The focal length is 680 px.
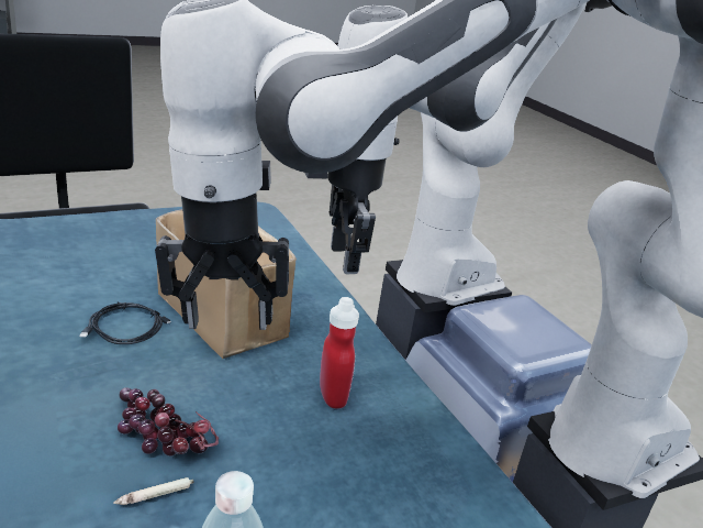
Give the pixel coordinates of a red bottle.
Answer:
(336,371)

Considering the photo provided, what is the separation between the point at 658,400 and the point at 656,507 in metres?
1.290

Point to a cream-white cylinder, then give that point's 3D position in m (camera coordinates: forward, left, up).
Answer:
[138, 497], at (0.828, 0.257, -0.282)

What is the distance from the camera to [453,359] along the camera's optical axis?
126.3 centimetres

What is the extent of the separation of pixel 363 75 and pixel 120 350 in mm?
723

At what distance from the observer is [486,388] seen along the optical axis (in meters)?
1.194

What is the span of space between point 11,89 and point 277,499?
1.604 metres

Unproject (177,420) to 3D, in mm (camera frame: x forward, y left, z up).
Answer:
(918, 234, -210)

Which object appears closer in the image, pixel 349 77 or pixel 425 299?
pixel 349 77

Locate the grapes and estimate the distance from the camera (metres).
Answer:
[133, 413], 0.939 metres

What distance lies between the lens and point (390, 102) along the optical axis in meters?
0.563

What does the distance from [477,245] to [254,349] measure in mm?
492

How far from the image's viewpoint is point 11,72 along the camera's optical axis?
6.328 feet

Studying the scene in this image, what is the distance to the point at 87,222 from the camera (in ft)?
4.791

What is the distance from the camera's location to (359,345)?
1.185 m

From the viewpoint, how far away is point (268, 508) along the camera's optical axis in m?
0.850

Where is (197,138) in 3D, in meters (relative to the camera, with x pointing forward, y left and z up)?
(0.624, 0.141, 0.115)

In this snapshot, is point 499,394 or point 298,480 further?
point 499,394

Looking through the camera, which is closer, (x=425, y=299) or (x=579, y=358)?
(x=579, y=358)

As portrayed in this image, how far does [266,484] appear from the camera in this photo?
34.80 inches
